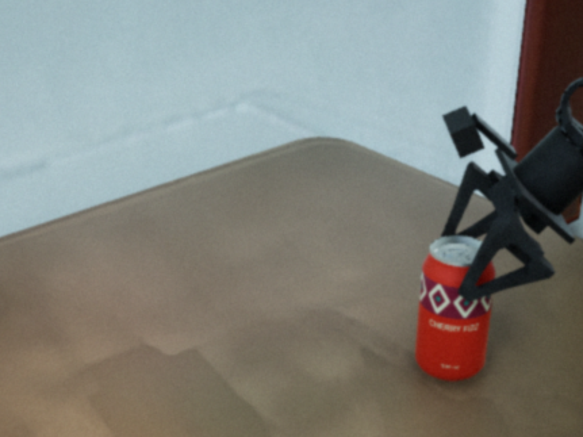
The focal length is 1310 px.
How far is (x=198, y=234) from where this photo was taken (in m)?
1.43

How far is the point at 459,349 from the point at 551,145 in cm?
19.9

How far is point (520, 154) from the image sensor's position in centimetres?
288.1

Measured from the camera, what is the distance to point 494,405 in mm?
1148

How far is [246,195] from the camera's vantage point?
1.52 metres

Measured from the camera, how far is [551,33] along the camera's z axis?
9.220 feet

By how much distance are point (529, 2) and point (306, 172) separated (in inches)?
50.68

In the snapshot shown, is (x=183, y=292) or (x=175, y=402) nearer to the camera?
(x=175, y=402)

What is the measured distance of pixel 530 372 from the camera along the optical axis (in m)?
1.20

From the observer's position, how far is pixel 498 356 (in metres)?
1.22

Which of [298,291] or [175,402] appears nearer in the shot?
[175,402]

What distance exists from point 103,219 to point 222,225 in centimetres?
13.1

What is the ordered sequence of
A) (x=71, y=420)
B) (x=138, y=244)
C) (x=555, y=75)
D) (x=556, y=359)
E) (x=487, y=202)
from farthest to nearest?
(x=555, y=75) → (x=487, y=202) → (x=138, y=244) → (x=556, y=359) → (x=71, y=420)

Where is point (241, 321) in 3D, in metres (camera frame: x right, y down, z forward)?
(-0.048, 0.099, 1.266)

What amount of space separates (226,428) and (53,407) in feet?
0.49

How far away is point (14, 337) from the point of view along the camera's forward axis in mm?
1227

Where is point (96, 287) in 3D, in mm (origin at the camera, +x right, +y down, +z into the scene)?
(-195, 69, 1317)

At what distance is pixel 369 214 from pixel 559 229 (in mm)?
418

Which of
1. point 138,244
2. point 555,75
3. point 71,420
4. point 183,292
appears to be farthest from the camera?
point 555,75

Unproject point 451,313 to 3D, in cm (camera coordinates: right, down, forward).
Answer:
(13.9, 8.3, 114.1)

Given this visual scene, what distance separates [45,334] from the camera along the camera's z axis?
123.3 centimetres

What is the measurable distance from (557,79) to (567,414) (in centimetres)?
184.7

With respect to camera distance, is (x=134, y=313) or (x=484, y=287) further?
(x=134, y=313)
